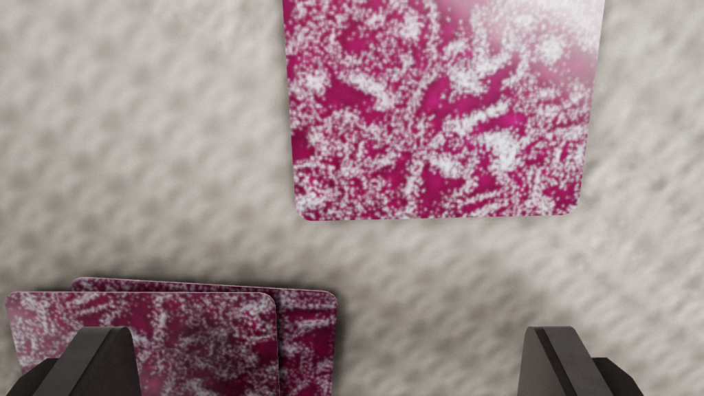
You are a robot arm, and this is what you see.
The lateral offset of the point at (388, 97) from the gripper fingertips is one centimetre to the right.
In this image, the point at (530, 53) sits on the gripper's right.
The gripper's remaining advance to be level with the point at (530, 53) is two centimetres.
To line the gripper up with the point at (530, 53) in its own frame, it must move five centimetres up.
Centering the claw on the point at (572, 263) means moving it five centimetres to the right and one centimetre up.
